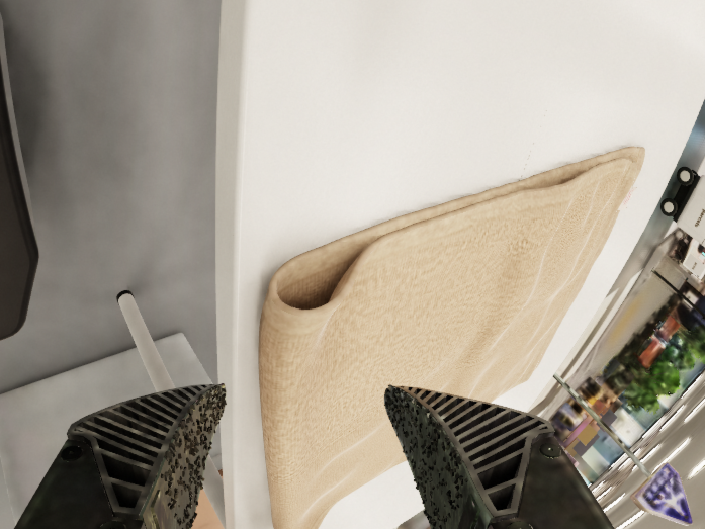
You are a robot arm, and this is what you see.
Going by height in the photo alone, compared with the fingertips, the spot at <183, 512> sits lower.
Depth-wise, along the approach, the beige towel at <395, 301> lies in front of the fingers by 10.3cm.
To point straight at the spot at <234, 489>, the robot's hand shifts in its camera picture down.
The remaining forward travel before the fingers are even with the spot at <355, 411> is 12.6cm.
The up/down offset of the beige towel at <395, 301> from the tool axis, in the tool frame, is 1.5cm down.
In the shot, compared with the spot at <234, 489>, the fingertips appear higher.
